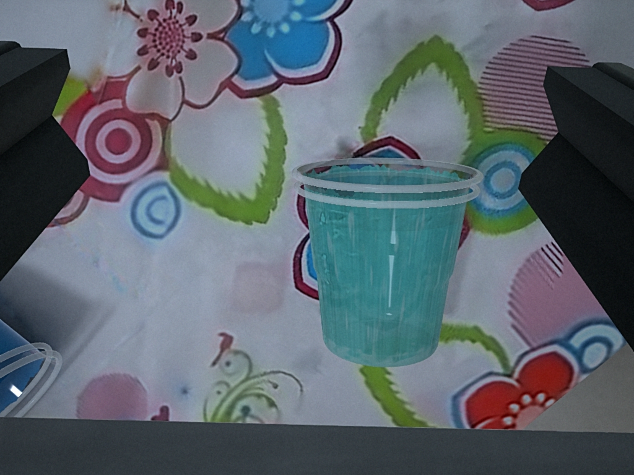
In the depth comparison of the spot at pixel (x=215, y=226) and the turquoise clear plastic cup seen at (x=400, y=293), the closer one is the turquoise clear plastic cup seen at (x=400, y=293).
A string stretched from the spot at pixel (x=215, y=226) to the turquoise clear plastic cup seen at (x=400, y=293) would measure 103 millimeters.
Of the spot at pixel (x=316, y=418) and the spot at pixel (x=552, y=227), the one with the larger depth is the spot at pixel (x=316, y=418).
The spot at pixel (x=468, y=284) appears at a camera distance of 278 millimeters.
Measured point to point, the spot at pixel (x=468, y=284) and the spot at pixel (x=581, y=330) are 62 millimeters apart.
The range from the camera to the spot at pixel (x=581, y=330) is 282 millimeters.
